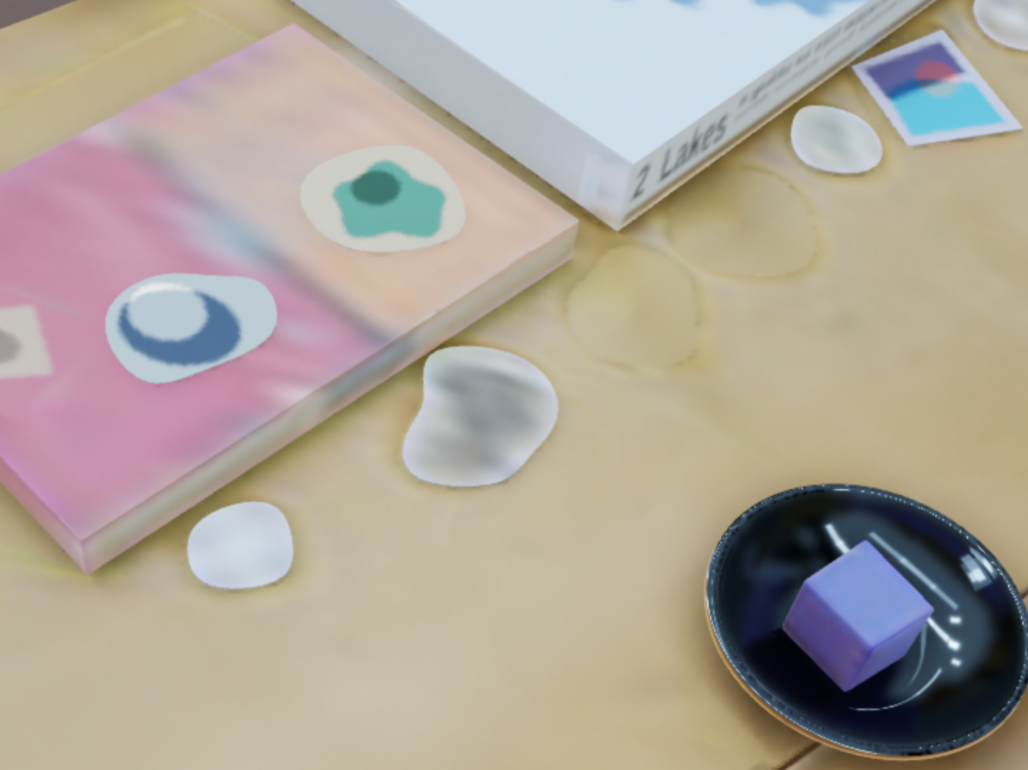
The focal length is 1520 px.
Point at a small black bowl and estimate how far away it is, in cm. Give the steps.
Pixel: (918, 713)
Opposite edges: (716, 545), (1020, 697)
Size in pixels = √((1020 - 716)² + (697 - 545)²) = 340 px
Real size ≈ 10.0 cm
Distance from the camera = focal length × real size / size in pixels = 1520 × 10.0 / 340 = 44.7 cm
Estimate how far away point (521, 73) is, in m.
0.61
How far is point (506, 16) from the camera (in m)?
0.64
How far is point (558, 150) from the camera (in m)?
0.61
